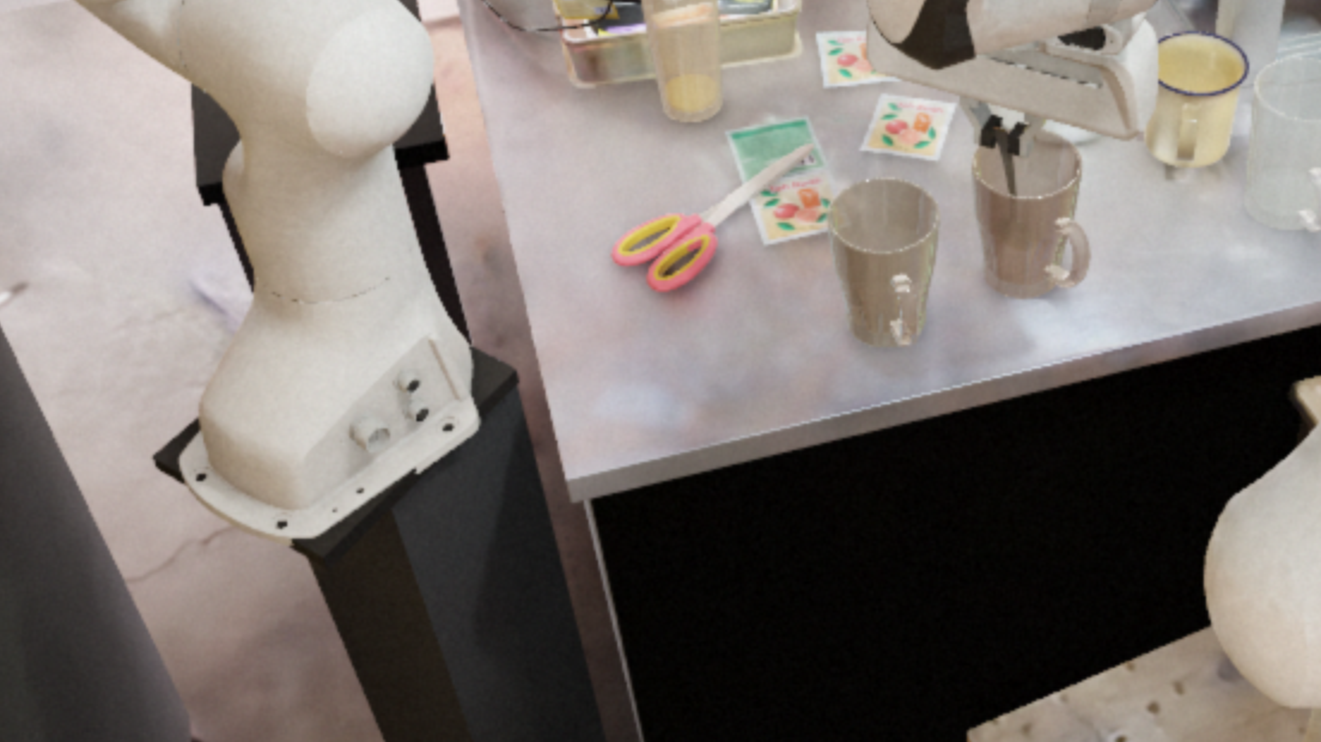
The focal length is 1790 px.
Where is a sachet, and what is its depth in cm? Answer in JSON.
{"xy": [776, 140], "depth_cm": 151.2}
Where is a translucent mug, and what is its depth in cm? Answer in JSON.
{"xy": [886, 216], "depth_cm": 133.9}
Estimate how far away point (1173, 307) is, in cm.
136.7
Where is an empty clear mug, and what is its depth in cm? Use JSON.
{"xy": [1291, 187], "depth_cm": 138.6}
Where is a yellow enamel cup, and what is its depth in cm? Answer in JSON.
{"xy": [1183, 135], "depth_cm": 141.1}
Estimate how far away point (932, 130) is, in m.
1.51
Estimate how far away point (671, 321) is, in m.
1.38
